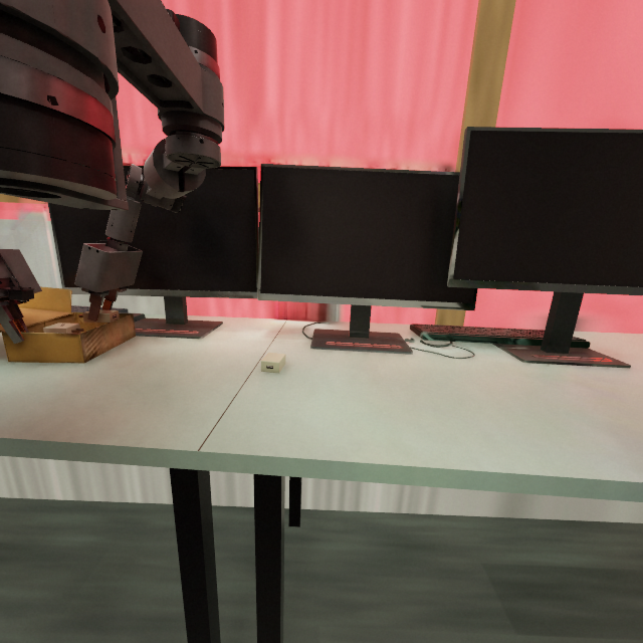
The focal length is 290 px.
Quick one: depth of the white plug adapter @ (275, 360)?
1: 905 mm 2: 321 mm 3: 1521 mm 4: 539 mm
4
What depth would a depth sensor at the camera report for the black monitor @ (338, 250)?
1: 333 mm 2: 658 mm
2
How far into the scene is the point at (185, 106), counting from the camera?
1: 573 mm 2: 329 mm
2
What's the 3D distance the black monitor @ (338, 250) to the black keyboard @ (524, 340)?
1: 263 mm 2: 1002 mm 3: 513 mm
3
hey which is further back, the point at (522, 214) or the point at (98, 239)
1: the point at (522, 214) 2: the point at (98, 239)
2
What's the z-distance of the black keyboard @ (524, 340) from the camera?
1: 725 mm 2: 472 mm 3: 308 mm 4: 1112 mm
1
Give me the range from the camera to the point at (487, 131).
1: 533 mm 2: 807 mm
1
Depth of the point at (286, 208) from the viewer?
1: 645 mm 2: 217 mm 3: 374 mm 4: 125 mm
1
